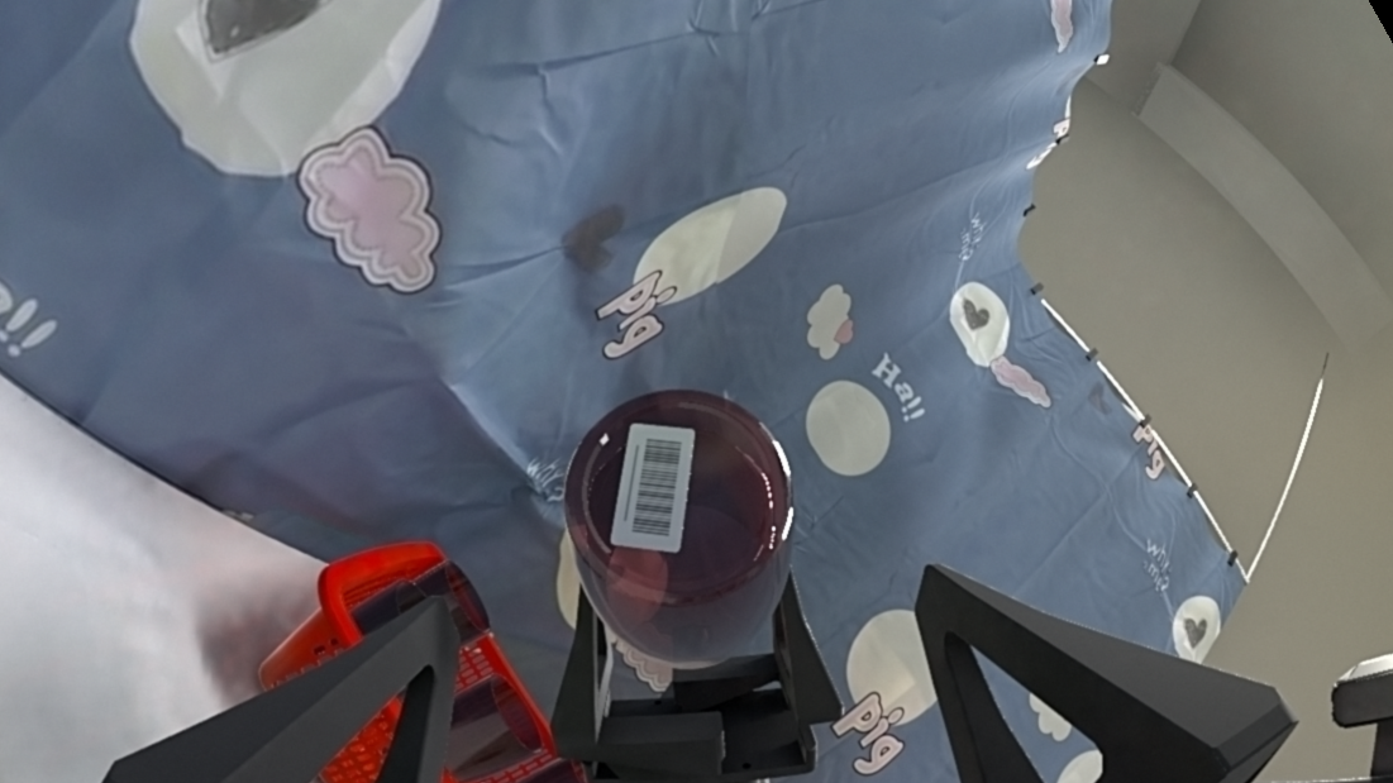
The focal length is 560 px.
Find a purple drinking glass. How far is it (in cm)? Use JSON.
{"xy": [673, 477], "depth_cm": 12.8}
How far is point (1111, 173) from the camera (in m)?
1.252
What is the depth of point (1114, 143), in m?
1.184
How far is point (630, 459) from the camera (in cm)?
13.1
